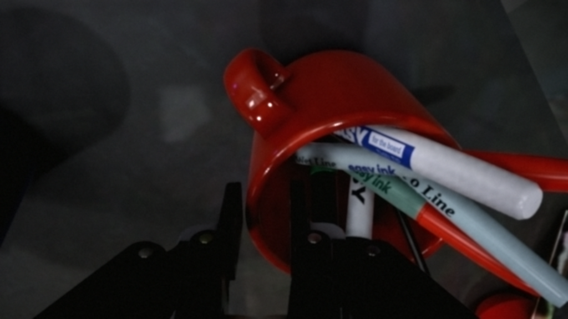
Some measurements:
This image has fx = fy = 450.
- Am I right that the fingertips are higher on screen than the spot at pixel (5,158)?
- No.
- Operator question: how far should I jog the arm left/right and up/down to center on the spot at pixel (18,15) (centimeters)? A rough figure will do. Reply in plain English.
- 11 cm left and 7 cm up.
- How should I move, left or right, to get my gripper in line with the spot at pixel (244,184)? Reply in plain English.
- I'm going with left.
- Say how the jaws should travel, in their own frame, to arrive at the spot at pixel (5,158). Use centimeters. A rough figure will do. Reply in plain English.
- Approximately 12 cm left, 1 cm up and 3 cm forward.
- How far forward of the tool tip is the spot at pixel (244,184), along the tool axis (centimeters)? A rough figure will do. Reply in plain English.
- About 7 cm, forward only.
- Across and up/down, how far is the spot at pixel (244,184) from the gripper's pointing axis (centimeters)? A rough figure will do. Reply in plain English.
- The alignment correction needed for the spot at pixel (244,184) in the gripper's own frame is 2 cm left and 4 cm down.
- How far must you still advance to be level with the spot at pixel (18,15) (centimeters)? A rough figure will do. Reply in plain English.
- Around 5 cm to go.
